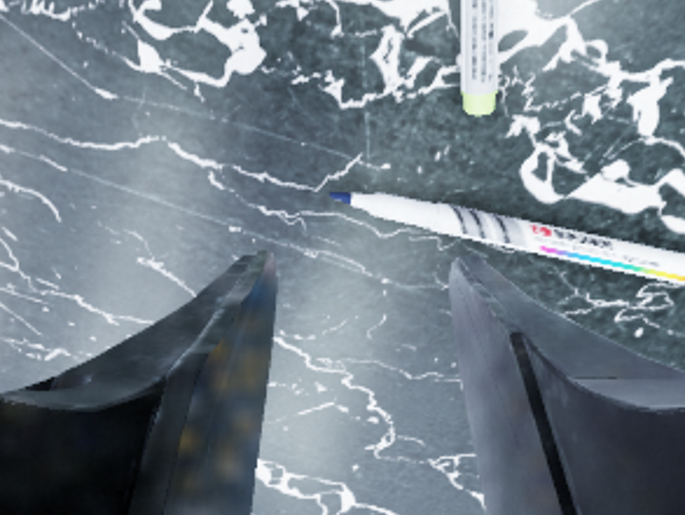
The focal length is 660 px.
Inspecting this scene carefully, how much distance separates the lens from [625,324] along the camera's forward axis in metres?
0.261

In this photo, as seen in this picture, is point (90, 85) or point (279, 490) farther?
point (279, 490)

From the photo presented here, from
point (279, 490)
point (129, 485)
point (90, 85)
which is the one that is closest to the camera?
point (129, 485)

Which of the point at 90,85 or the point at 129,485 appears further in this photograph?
the point at 90,85

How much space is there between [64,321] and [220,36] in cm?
13.6

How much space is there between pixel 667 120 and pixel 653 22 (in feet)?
0.110

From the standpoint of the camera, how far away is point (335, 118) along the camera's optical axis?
21.3cm

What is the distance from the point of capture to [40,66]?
20.4 centimetres

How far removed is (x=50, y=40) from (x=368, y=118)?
10.2 centimetres

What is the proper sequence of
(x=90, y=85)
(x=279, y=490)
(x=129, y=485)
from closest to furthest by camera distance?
(x=129, y=485) < (x=90, y=85) < (x=279, y=490)

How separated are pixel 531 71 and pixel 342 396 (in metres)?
0.154

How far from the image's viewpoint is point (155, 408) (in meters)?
0.077

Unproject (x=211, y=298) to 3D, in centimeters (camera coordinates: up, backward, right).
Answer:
(-0.7, -11.3, -2.2)

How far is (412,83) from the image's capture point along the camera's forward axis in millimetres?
206

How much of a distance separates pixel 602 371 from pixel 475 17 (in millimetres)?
132

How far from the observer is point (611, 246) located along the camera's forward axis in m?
0.230

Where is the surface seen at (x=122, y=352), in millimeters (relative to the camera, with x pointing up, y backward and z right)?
(-13, -91, -30)

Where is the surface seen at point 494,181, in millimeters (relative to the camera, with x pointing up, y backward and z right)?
(26, -226, 52)

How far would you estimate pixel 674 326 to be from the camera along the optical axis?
0.261 metres

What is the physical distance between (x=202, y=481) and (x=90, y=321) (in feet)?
0.639

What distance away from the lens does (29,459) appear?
4.8cm

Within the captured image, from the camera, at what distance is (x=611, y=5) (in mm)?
192
